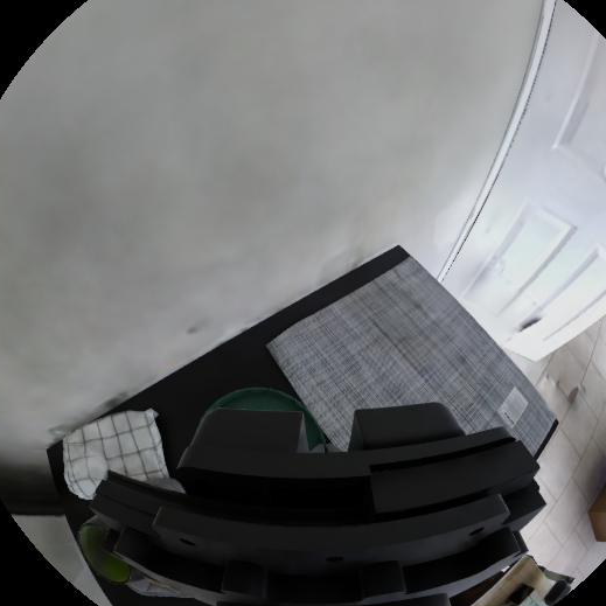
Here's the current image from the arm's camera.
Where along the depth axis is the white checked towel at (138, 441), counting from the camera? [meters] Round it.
0.32 m.

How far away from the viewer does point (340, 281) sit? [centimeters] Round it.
47 cm.

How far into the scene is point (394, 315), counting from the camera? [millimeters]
428 mm.

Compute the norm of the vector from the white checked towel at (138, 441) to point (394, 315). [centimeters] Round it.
47 cm.

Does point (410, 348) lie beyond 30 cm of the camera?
Yes.

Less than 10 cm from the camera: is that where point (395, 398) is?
No.

